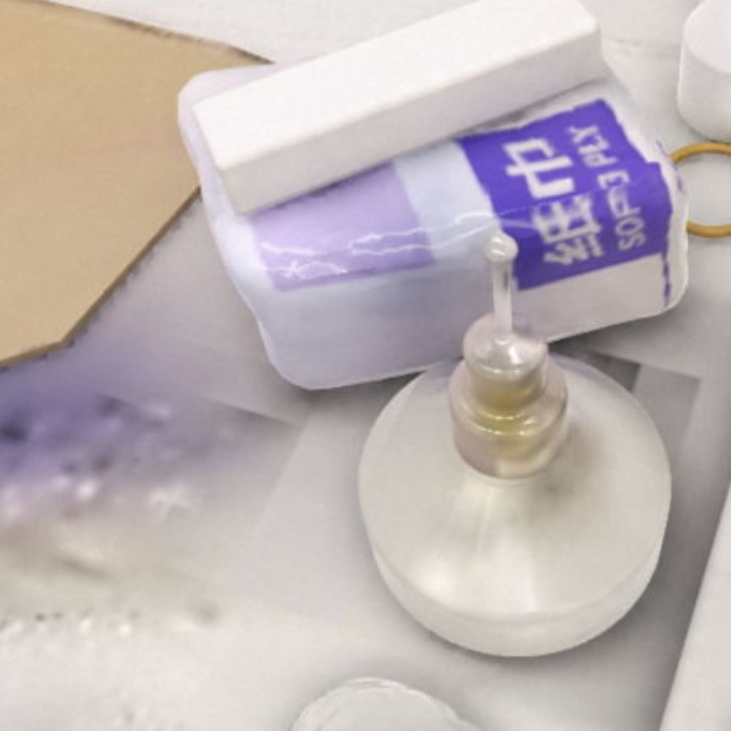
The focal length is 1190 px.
(1) From this vantage point, how far off is the white rectangular block in millimetres?
Solution: approx. 292 mm
(2) How wide is the white rectangular block where the fingers would close on it in millimetres?
Solution: approx. 31 mm
(3) Give me the longest visible dimension of the white rectangular block. Measure in millimetres.
Solution: approx. 100 mm
